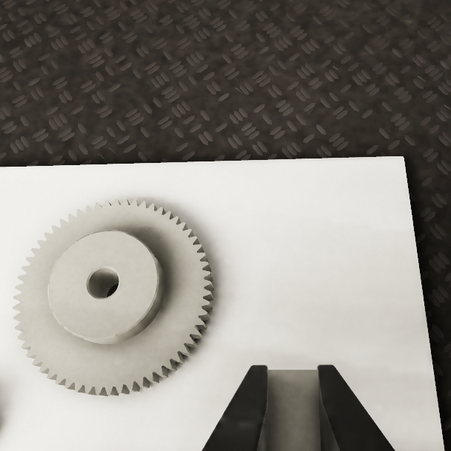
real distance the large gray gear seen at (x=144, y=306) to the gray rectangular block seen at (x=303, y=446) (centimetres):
6
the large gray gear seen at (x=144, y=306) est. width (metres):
0.06
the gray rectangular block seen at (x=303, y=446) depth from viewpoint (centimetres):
12
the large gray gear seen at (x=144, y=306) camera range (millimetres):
162
